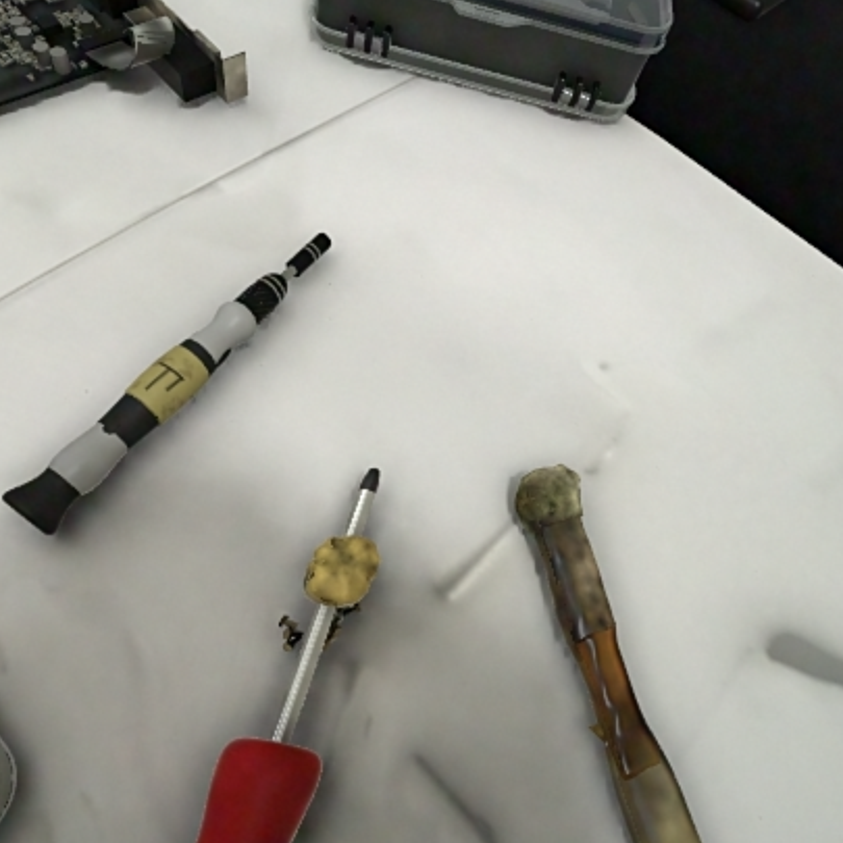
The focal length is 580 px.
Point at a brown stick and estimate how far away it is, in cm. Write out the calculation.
Pixel: (667, 808)
Edge pixels: (612, 783), (670, 763)
Apparent span = √((670 - 612)² + (783 - 763)²) = 61 px
Physical span ≈ 1.7 cm
Distance from the camera = focal length × physical span / apparent span = 580 × 1.7 / 61 = 16.2 cm
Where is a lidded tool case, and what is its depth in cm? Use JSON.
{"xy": [402, 1], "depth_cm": 25.4}
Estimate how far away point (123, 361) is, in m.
0.198
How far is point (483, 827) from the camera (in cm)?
15.6
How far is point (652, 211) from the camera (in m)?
0.263
